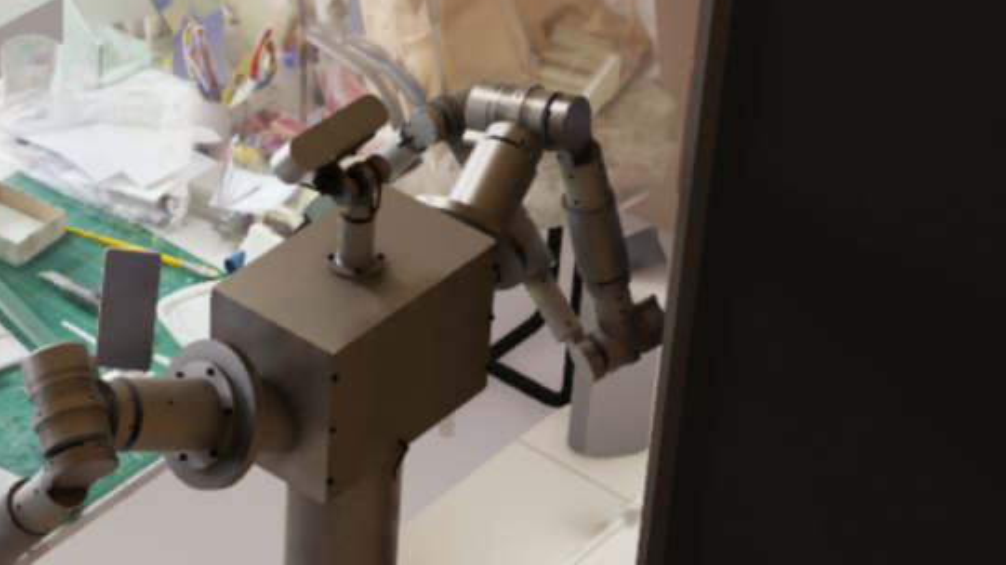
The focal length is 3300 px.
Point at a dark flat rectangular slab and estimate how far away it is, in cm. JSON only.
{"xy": [118, 350], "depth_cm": 428.2}
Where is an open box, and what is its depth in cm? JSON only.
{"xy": [17, 236], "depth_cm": 464.5}
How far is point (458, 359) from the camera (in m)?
3.813
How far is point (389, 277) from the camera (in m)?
3.708
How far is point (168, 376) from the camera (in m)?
3.684
